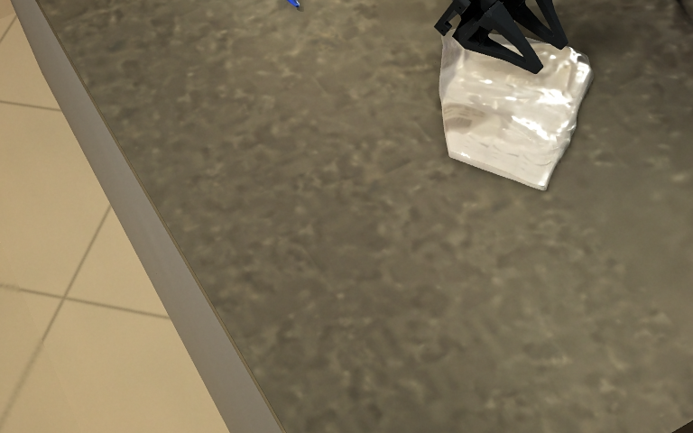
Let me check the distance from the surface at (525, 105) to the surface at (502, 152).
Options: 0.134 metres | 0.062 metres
0.062 metres
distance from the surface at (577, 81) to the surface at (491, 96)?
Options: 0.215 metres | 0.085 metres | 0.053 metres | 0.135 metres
0.085 metres
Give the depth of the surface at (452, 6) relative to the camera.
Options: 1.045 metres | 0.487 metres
1.045 metres
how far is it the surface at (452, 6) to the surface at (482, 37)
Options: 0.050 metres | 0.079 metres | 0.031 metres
0.050 metres
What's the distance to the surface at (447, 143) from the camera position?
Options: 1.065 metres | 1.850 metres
1.065 metres
